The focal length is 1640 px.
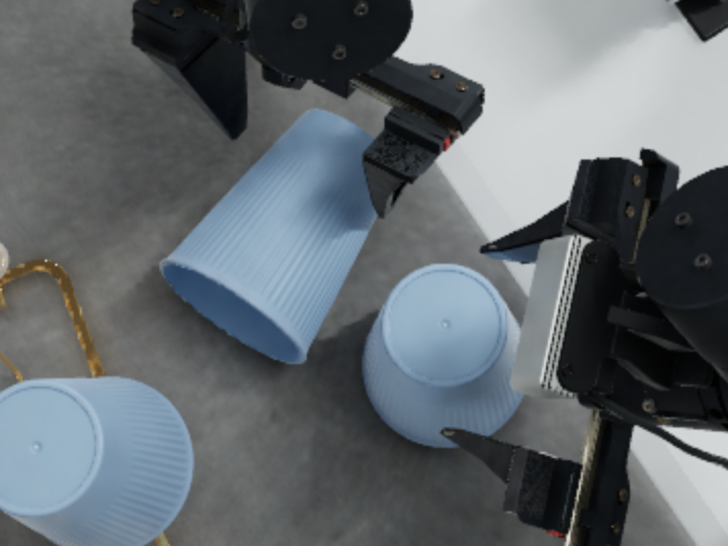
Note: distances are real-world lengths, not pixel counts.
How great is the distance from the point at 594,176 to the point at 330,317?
203 mm

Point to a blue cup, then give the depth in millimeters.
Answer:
(301,248), 780 millimeters

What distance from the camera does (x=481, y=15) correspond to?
86.9cm

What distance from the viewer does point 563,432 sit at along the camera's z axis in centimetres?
82.3

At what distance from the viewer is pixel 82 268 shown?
0.855 m

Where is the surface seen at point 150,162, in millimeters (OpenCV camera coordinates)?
(-111, -58, 866)

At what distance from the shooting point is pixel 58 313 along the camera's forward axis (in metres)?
0.851

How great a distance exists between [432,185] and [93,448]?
0.828ft

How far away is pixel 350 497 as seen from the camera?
822mm

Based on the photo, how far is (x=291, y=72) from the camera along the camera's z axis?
0.635 metres

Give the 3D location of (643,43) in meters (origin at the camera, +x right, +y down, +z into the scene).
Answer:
(0.148, -0.121, 0.859)

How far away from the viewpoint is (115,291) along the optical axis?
85.2 centimetres

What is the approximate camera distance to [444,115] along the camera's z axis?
718 mm
